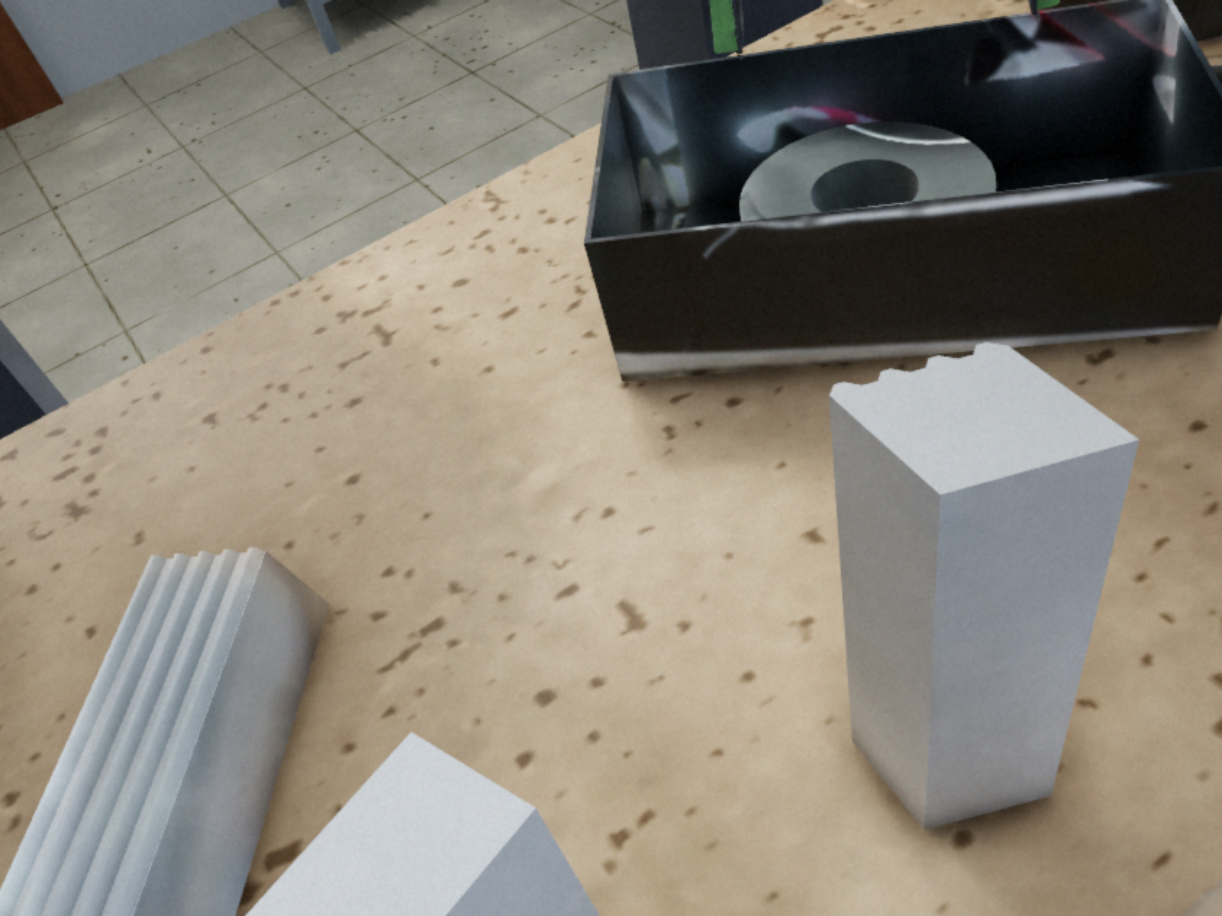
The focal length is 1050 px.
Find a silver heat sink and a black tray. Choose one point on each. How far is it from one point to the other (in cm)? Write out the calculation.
Silver heat sink: pixel (163, 881), depth ≈ 23.2 cm
Black tray: pixel (1109, 112), depth ≈ 35.6 cm
Offset in the image plane ≈ 34.7 cm
Depth offset = 35.6 − 23.2 = 12.4 cm
Total distance = √(offset in the image plane² + depth offset²) = √(34.7² + 12.4²) = 36.8 cm
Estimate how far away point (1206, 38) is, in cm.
40.5
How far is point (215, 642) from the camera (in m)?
0.27
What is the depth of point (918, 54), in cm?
34.6
